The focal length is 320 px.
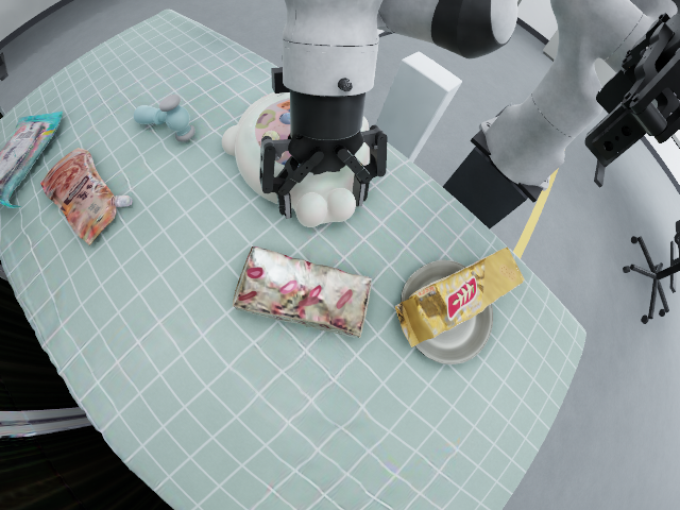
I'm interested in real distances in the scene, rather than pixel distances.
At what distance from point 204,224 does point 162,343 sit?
16.1 centimetres

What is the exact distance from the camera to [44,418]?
1.078 ft

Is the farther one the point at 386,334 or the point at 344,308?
the point at 386,334

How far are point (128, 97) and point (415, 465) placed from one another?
2.438 feet

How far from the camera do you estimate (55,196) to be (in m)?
0.345

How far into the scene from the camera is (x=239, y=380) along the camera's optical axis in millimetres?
330

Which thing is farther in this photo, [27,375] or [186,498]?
[27,375]

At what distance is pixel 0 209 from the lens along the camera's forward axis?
0.322 meters

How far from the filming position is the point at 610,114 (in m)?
0.122

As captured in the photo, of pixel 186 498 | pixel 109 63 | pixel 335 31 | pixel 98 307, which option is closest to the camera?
pixel 335 31

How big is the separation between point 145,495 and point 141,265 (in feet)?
1.679

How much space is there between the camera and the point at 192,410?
12.03 inches

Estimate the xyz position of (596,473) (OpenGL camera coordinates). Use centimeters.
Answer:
(132.0, -112.3, -97.4)

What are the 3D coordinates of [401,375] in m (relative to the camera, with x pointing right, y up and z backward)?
(0.075, -0.148, -0.366)

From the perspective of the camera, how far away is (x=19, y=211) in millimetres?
331

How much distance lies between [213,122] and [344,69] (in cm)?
30.7

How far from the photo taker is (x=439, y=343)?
0.388m
